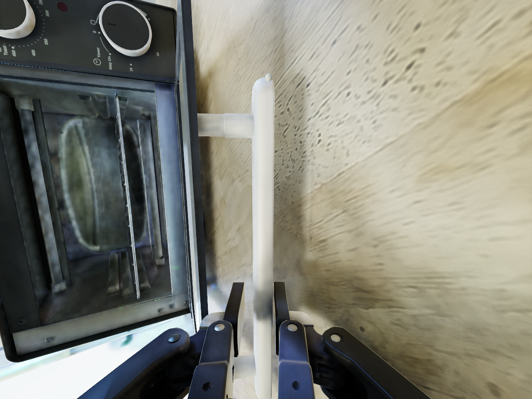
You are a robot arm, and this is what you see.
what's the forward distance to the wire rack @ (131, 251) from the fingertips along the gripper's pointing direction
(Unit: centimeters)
15

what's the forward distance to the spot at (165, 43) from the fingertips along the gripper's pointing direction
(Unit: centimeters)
13

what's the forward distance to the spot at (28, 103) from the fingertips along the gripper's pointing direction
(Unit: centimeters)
14

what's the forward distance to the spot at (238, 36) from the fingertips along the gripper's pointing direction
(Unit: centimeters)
7

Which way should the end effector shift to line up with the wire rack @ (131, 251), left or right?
left

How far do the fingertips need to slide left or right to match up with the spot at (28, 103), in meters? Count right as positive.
-0.27

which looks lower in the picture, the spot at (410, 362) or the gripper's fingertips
the spot at (410, 362)

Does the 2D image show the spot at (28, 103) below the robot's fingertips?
no

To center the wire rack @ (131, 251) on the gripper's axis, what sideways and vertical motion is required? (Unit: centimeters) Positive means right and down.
-18, 4

